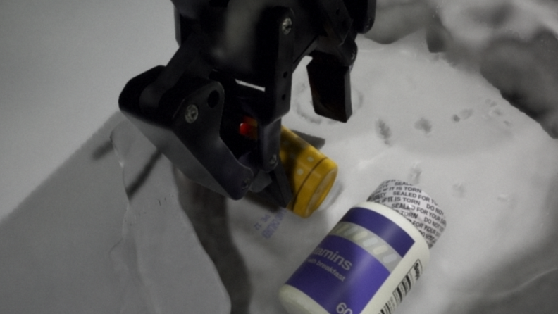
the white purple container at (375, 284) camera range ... 186 millimetres
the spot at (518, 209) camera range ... 244 millimetres
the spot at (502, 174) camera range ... 261 millimetres
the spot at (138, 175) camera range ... 196 millimetres
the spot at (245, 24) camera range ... 140 millimetres
